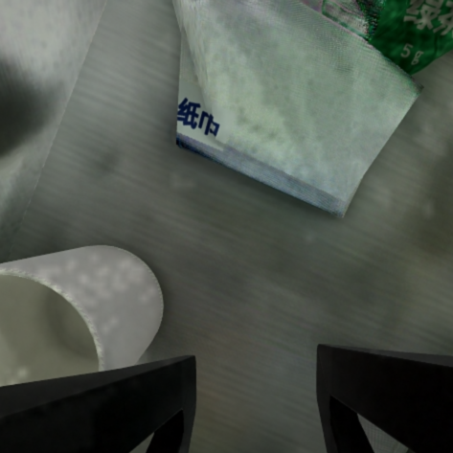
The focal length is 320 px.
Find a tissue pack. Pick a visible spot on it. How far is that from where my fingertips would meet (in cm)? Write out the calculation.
Where the fingertips would meet: pixel (256, 375), depth ~ 8.4 cm
Tissue pack: pixel (306, 95), depth ~ 18.2 cm
Forward = object depth - fingertip depth = 18.2 - 8.4 = 9.8 cm
Right of the fingertips ~ 2.9 cm
Down from the fingertips ~ -11.4 cm
Straight-line distance = sqrt(forward**2 + right**2 + down**2) = sqrt(9.8**2 + 2.9**2 + (-11.4)**2) = 15.3 cm
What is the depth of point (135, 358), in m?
0.171
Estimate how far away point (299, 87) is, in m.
0.181
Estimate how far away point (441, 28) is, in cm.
17.2
